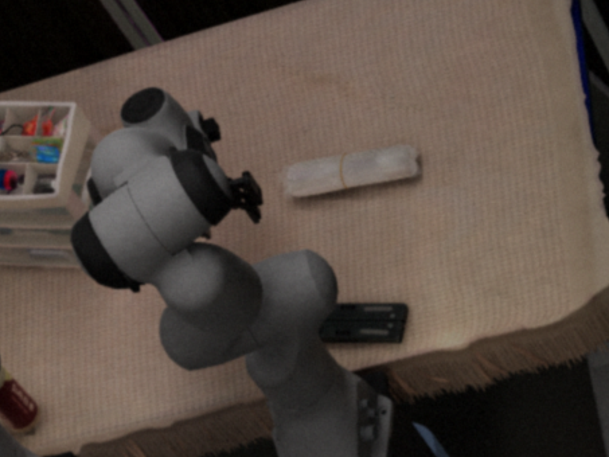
Operator: Where along the depth axis is the surface at [399, 135], counting from the camera in m? Roughly is fine. Tell me briefly.
Robot: Close to 4.6 m.
Operator: What's the z-distance of the surface at [363, 47] from the camera in m? Roughly is fine. Answer in a sentence.
Robot: The depth is 4.8 m.
Operator: From the camera, how far is the surface at [6, 128] in m? Roughly is fine. Answer in a sentence.
Robot: It's roughly 4.6 m from the lens.
Operator: Say whether the surface at [4, 157] is located less than 3.6 m from the camera that shot this.
Robot: No
Operator: What's the depth of the surface at [390, 73] in this frame in m? Roughly is fine. Tell me briefly.
Robot: Roughly 4.7 m.
